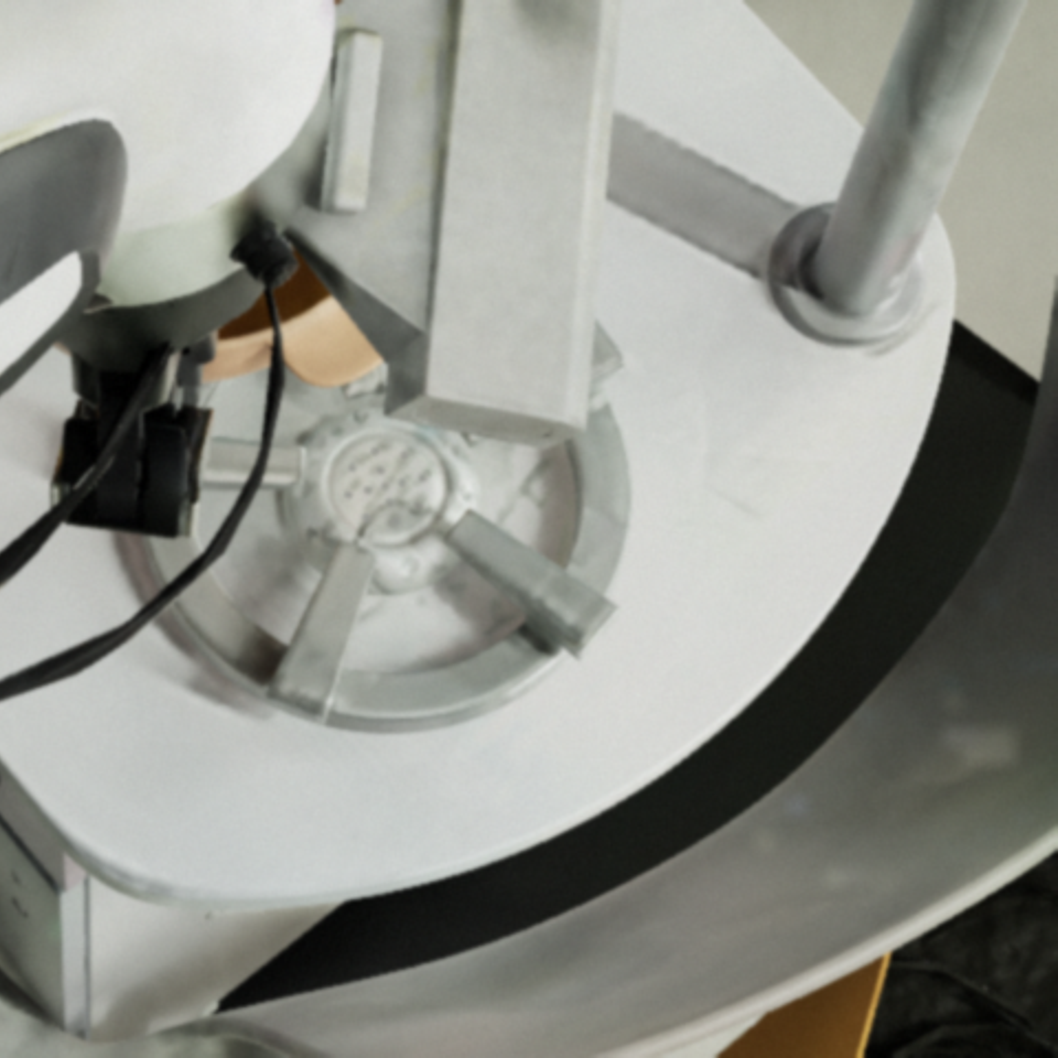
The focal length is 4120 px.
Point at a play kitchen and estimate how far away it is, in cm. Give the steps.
Location: (408, 501)
Opposite edges: (367, 407), (484, 715)
Size in the image = √((484 − 367)² + (715 − 407)²) = 329 px
Actual size ≈ 9.1 cm
Depth = focal length × actual size ÷ size in the image = 4120 × 9.1 ÷ 329 = 114.0 cm
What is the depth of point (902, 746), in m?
1.297
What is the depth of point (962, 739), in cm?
128.0
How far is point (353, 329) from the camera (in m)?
1.002
